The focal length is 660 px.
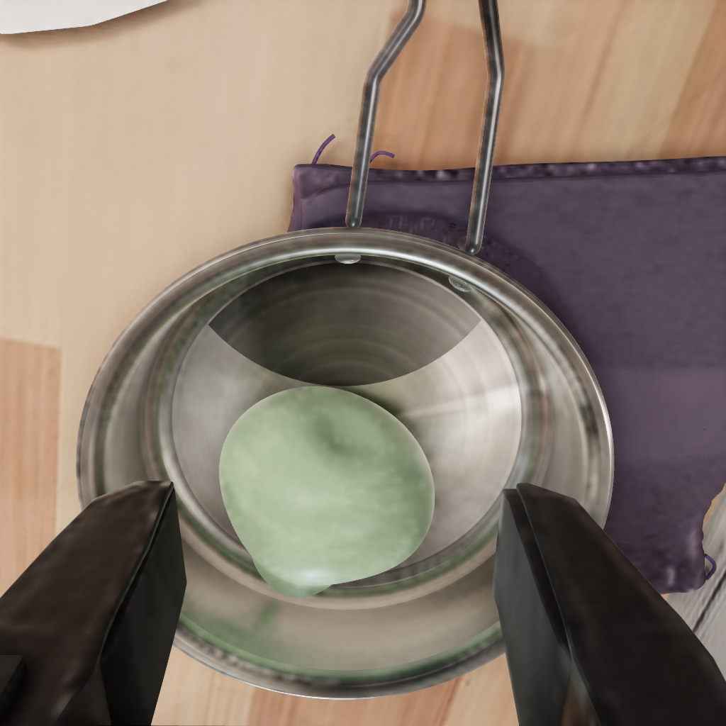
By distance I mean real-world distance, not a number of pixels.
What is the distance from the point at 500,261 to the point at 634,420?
0.049 meters

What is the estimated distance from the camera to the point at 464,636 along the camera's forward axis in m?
0.141

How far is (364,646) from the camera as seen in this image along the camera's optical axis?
14.7cm

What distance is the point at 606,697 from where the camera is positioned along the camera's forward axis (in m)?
0.067

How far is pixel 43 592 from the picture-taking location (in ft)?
0.271

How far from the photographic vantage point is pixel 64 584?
8.4 centimetres

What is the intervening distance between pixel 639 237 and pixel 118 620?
4.47 inches

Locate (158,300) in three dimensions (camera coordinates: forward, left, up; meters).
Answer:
(0.109, 0.033, 0.010)

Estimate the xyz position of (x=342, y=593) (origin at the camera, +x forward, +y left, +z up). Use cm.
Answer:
(16.1, 0.5, -5.6)

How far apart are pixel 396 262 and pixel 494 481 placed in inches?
2.21

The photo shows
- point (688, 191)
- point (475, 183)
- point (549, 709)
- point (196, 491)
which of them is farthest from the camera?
point (196, 491)

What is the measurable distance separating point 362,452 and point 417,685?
0.057m

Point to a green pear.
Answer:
[293, 452]

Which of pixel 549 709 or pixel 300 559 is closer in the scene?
pixel 549 709

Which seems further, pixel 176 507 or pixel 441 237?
pixel 441 237

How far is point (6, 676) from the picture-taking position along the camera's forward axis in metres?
0.068

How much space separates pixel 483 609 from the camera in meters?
0.143

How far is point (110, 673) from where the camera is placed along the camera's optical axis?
0.077m
